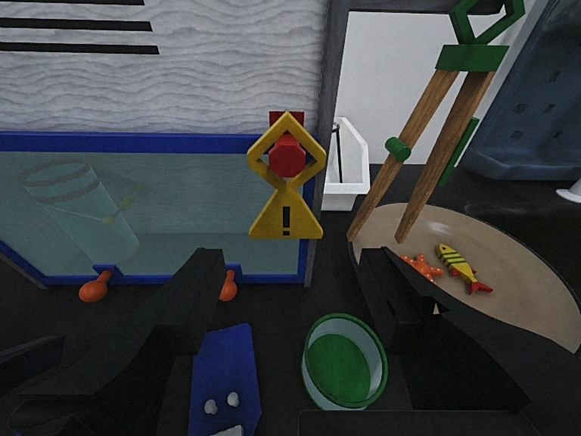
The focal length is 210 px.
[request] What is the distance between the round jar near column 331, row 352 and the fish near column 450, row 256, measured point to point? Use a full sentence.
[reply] A string stretched from the round jar near column 331, row 352 to the fish near column 450, row 256 would measure 19.0 cm.
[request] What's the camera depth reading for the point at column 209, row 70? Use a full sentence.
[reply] The z-distance from the camera to the point at column 209, row 70 is 12.6 cm.
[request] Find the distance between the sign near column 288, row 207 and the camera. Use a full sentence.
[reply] In this image, the depth of the sign near column 288, row 207 is roughly 15.2 cm.
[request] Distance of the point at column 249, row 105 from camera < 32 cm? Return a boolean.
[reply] true
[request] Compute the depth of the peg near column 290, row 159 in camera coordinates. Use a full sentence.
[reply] The distance between the lens and the peg near column 290, row 159 is 10.7 cm.
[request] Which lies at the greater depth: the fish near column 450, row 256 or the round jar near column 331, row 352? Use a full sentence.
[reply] Comparing how far the fish near column 450, row 256 and the round jar near column 331, row 352 are from the camera, the farther is the fish.
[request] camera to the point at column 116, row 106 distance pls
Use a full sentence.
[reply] From the lens, the point at column 116, row 106 is about 13.7 cm away.
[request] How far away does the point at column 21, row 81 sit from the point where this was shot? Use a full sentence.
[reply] By my estimate, the point at column 21, row 81 is 12.7 cm from the camera.
